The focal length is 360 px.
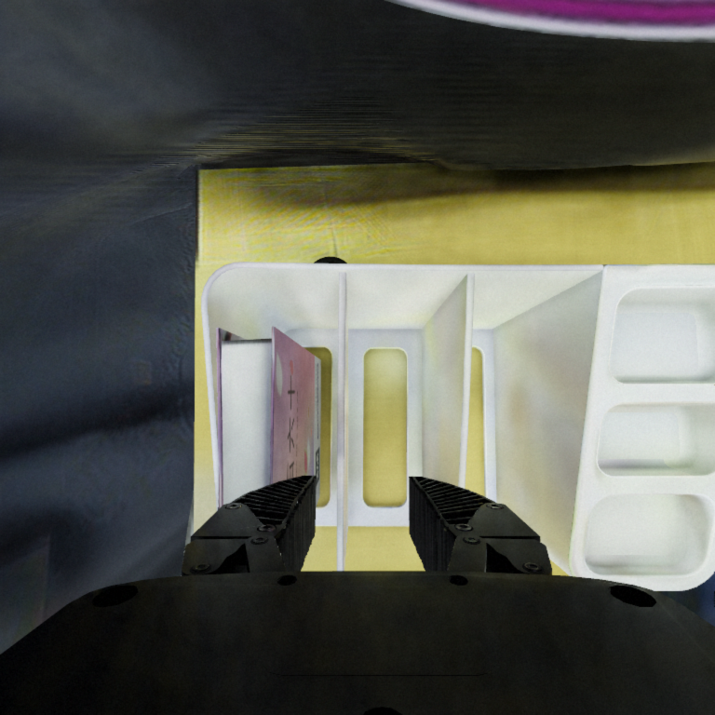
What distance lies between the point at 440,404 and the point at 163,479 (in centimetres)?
85.4

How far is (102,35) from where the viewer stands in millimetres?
144

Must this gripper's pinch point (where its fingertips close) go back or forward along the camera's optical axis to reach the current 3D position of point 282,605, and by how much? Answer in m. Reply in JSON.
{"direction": "back", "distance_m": 0.124}

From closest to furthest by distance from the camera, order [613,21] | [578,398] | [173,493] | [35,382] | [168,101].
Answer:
[613,21], [168,101], [578,398], [35,382], [173,493]

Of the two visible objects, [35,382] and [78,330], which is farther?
[78,330]

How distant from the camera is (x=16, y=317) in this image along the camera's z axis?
478 mm

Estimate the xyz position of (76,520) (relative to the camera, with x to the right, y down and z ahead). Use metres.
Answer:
(-0.490, 0.285, 0.637)

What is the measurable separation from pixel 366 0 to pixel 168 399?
95.4 cm

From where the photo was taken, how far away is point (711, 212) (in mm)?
431

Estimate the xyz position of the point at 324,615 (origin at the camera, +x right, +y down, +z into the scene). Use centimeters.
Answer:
(-0.4, 3.1, 4.4)

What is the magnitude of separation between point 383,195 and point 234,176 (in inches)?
7.08

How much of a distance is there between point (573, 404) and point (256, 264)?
0.788 feet

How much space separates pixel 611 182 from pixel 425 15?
432 millimetres

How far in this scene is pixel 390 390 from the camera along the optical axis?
41.5 cm

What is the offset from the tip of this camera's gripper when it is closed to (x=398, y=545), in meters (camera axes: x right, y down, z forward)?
(0.043, 0.138, 0.231)

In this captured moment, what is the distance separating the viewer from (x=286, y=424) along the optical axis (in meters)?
0.216

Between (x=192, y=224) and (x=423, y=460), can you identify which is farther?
(x=192, y=224)

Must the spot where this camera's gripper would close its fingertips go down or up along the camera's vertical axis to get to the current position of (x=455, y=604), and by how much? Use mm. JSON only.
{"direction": "up", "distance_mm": 37}

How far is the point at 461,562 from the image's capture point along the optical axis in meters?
0.085

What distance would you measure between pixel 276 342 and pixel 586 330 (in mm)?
206

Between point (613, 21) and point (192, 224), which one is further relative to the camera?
point (192, 224)

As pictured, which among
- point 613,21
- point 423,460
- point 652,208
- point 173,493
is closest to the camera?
point 613,21

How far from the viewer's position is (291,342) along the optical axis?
236 millimetres

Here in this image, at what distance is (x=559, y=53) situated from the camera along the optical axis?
157 mm

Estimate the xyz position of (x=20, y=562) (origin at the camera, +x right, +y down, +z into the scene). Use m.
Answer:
(-0.490, 0.298, 0.529)

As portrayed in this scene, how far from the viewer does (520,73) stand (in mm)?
177

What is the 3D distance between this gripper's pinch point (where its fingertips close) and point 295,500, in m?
0.047
